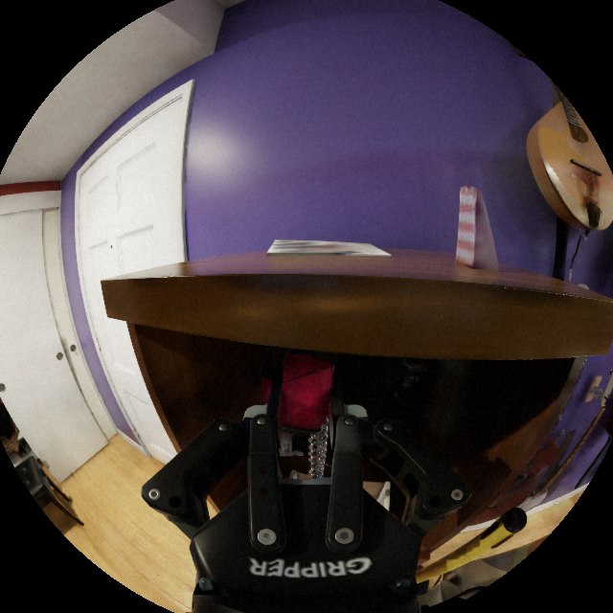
left or right from the gripper to the spot at <326, 224>: Right.
side shift to align with the spot at <361, 239>: Right by 116 millimetres.
TCP lateral offset to the spot at <239, 369>: Left by 104 millimetres.
the spot at <326, 224> forward separation from the jaw tips along the gripper's pointing direction: 389 millimetres.
